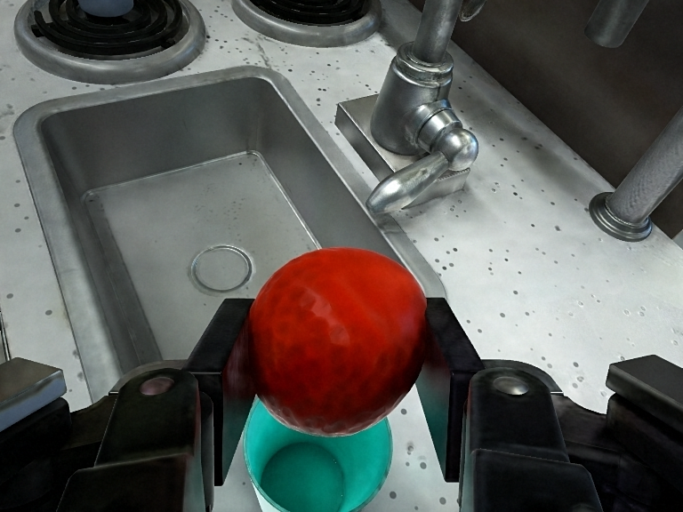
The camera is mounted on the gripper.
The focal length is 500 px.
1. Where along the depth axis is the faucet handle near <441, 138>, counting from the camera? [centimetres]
29.2 centimetres.
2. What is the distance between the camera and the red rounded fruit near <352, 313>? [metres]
0.095 metres.
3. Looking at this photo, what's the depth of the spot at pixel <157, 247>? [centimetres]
35.4 centimetres.
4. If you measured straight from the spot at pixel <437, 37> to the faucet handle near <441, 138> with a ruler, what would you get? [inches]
2.1 inches.
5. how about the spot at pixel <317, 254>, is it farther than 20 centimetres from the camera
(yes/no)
No.
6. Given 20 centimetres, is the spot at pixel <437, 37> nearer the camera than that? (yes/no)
No.
